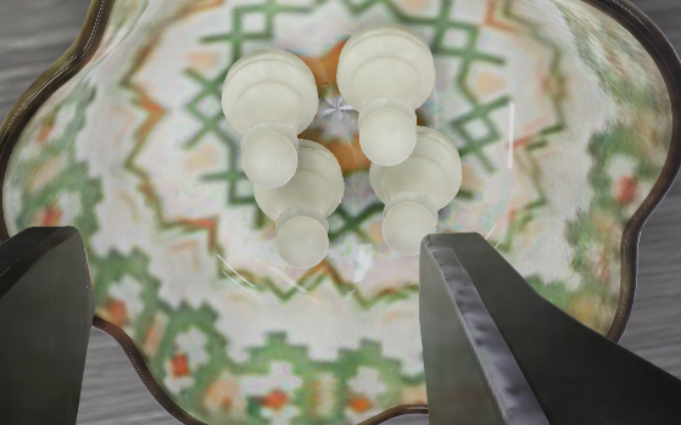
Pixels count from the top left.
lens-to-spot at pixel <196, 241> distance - 17.1 cm
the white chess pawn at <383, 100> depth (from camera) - 14.0 cm
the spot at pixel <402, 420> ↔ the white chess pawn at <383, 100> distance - 10.7 cm
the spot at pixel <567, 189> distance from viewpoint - 15.6 cm
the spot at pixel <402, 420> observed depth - 22.3 cm
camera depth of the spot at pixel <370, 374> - 16.9 cm
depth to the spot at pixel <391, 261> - 17.7 cm
